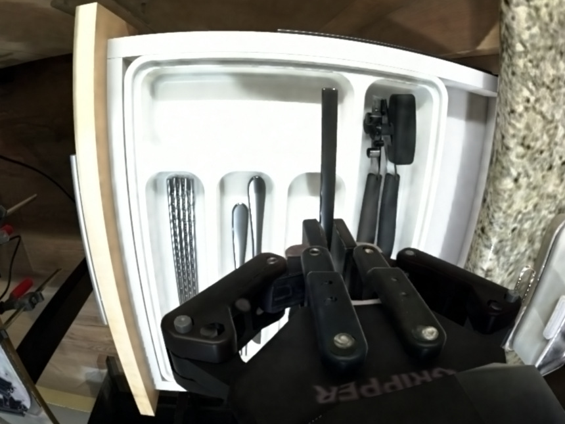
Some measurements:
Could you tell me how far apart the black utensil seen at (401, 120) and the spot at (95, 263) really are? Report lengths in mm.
Around 313 mm.

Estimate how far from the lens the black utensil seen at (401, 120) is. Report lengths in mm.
Around 269 mm.

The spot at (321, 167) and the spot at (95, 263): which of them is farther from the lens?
The spot at (95, 263).

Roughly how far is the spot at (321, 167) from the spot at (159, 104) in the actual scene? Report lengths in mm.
Around 197 mm.

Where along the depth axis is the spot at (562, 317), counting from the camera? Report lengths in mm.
Around 217 mm.

